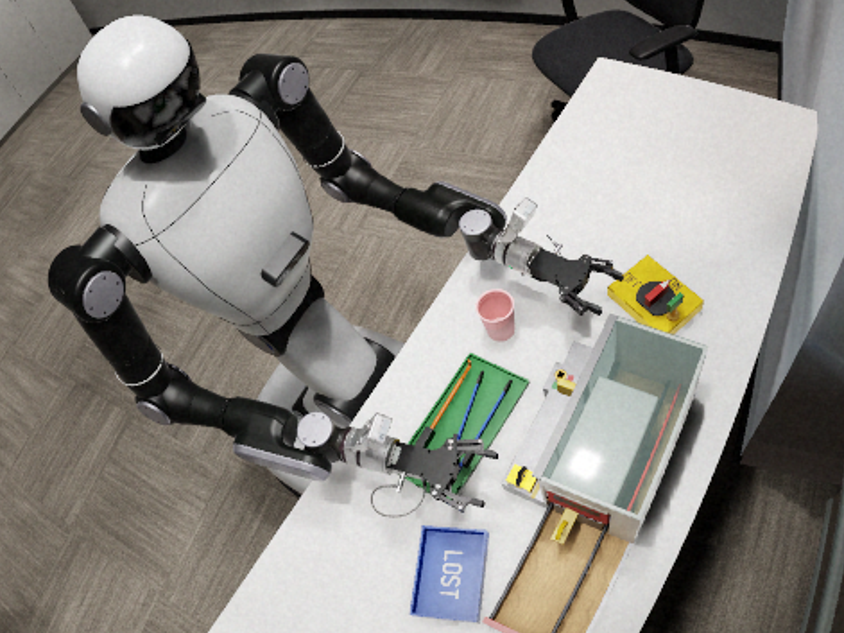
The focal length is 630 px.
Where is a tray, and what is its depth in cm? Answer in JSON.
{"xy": [461, 398], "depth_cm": 108.0}
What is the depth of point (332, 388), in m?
1.274
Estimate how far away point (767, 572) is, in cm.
138.7
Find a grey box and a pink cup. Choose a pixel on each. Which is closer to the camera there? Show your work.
Grey box: at (613, 425), depth ≈ 82.8 cm
Pink cup: at (502, 323), depth ≈ 107.9 cm
Compare the depths: 82.8 < 107.9
Closer to the camera: grey box
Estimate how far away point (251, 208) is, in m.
0.910
